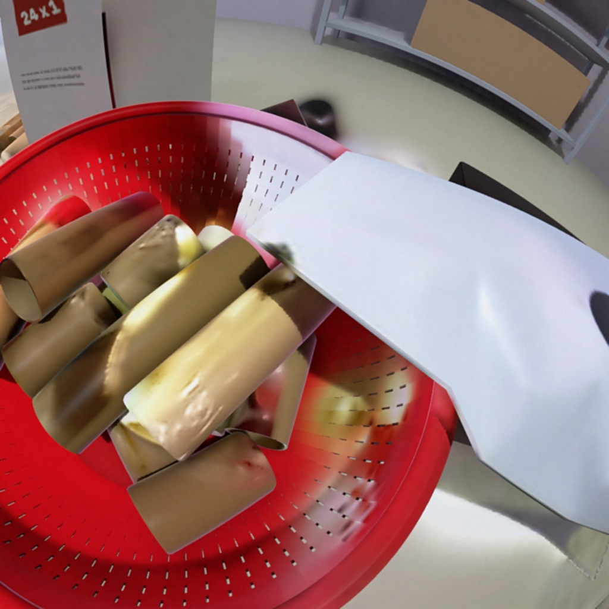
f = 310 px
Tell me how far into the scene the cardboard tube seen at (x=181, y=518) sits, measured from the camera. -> approx. 14.7 centimetres
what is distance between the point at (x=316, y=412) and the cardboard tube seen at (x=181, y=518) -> approx. 14.9 centimetres
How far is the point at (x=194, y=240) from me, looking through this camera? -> approx. 25.1 centimetres
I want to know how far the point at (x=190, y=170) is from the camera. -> approx. 32.4 centimetres
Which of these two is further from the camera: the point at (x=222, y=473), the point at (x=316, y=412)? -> the point at (x=316, y=412)
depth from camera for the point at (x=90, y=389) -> approx. 16.8 centimetres
